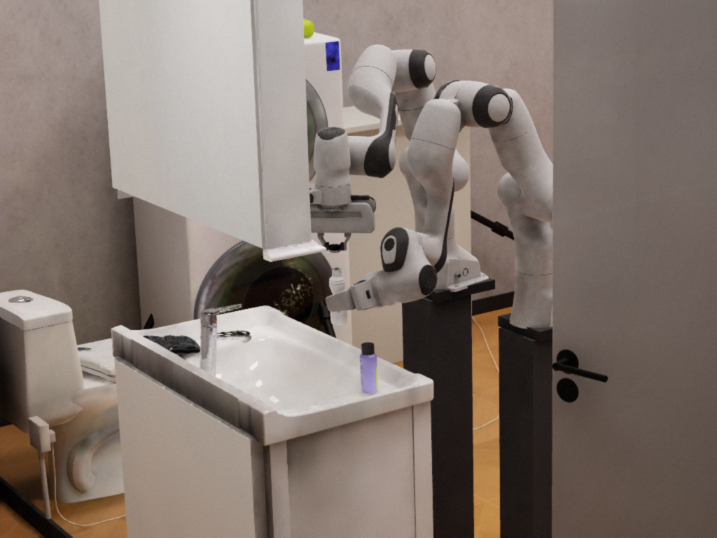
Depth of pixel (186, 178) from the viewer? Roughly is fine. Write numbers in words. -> three hundred seventy-eight centimetres
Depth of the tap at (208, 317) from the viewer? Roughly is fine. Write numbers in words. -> four hundred centimetres
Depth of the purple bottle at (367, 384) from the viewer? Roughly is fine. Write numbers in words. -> three hundred ninety-seven centimetres
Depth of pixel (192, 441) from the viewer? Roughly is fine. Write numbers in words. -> four hundred centimetres
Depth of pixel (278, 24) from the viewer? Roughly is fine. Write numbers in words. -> three hundred forty-three centimetres
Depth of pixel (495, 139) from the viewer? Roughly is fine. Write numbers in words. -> four hundred seven centimetres
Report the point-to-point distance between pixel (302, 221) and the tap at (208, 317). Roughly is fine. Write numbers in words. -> fifty-four centimetres
